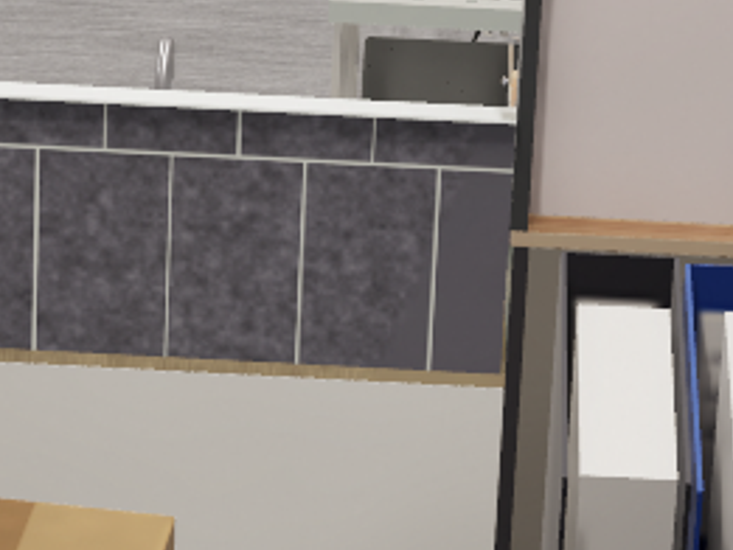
Operator: The spot at (431,57) is how far from the camera?
Robot: roughly 4.92m
Operator: Is the spot at (647,461) in front of the spot at (686,197), as seen from the camera? Reply YES or NO.
Robot: YES
Operator: Could you estimate how far the spot at (327,514) is from the camera?
Robot: roughly 4.14m
Operator: Could you estimate how much farther the spot at (220,7) is from the camera than the spot at (622,96)?
Robot: roughly 1.87m
